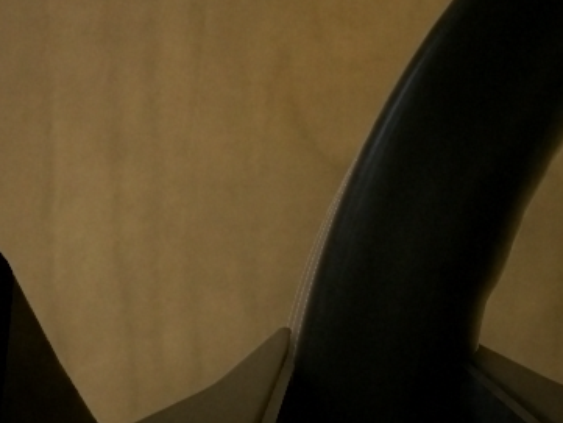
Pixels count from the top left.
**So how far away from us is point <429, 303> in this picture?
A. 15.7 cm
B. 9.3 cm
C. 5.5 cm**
B

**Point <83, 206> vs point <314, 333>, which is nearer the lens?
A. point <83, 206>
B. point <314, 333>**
B

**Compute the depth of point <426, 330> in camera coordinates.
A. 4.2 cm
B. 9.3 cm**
B

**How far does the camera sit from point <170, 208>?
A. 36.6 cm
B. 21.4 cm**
B

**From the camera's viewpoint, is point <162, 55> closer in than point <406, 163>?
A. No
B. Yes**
A

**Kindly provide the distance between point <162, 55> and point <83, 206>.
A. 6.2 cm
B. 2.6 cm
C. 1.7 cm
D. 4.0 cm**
D

